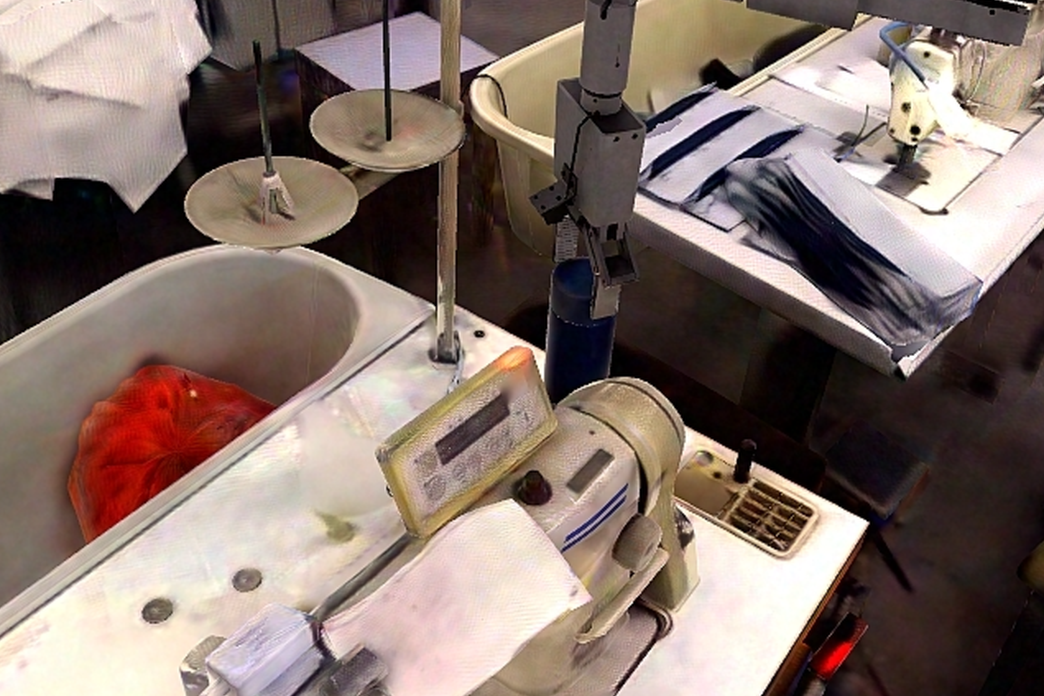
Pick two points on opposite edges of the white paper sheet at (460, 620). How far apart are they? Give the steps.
True span ~ 9.3 cm
Opposite edges: (411, 558), (499, 669)
Span in the image = sqrt((499 - 411)**2 + (669 - 558)**2) = 142 px
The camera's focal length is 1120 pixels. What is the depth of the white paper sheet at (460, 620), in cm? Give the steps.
Depth = focal length * true span / span in the image = 1120 * 9.3 / 142 = 73.4 cm
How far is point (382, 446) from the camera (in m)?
0.758
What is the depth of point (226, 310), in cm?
138.3
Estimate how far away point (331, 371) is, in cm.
119.4
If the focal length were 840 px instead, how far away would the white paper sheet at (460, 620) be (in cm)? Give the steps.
Depth = focal length * true span / span in the image = 840 * 9.3 / 142 = 55.0 cm
